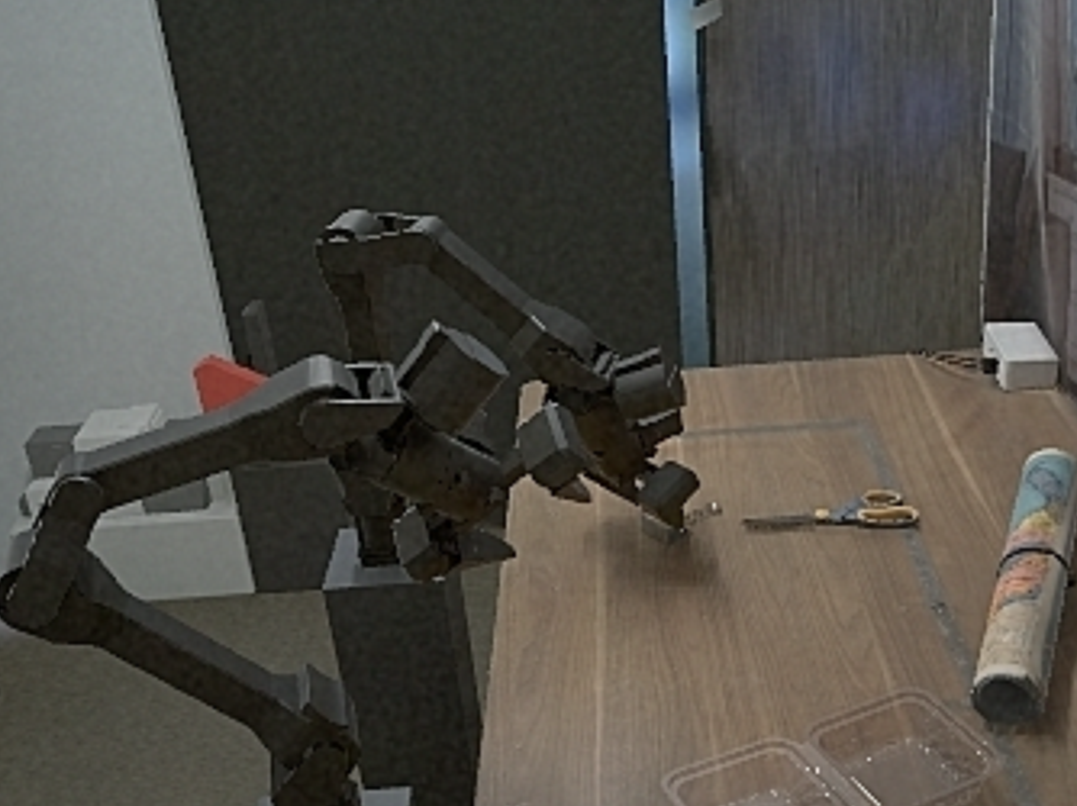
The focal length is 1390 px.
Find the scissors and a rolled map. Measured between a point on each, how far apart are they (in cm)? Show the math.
Scissors: pixel (865, 514), depth ≈ 161.3 cm
Rolled map: pixel (1023, 627), depth ≈ 130.3 cm
Offset in the image plane ≈ 13.2 cm
Depth offset = 161.3 − 130.3 = 31.0 cm
Straight-line distance = √(offset in the image plane² + depth offset²) = √(13.2² + 31.0²) = 33.7 cm
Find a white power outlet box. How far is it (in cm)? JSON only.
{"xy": [1036, 359], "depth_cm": 186.3}
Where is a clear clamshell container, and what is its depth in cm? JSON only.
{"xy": [914, 756], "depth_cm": 124.2}
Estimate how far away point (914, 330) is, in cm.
322.1
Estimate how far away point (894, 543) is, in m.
1.569
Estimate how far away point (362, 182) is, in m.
3.047
